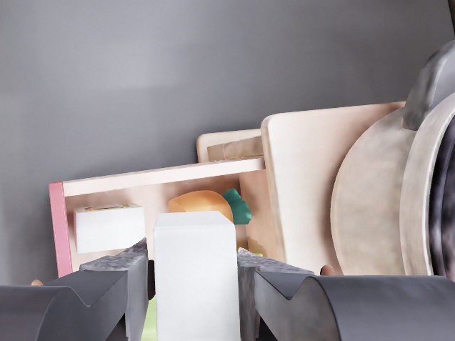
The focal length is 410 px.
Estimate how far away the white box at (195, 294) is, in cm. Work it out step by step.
True span ≈ 2.1 cm
Endpoints: (155, 296), (238, 292)
Apparent span = √((238 − 155)² + (296 − 292)²) = 83 px
Distance = focal length × true span / apparent span = 410 × 2.1 / 83 = 10.4 cm
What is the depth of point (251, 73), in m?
0.308
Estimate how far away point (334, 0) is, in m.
0.338
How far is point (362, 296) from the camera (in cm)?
5.0
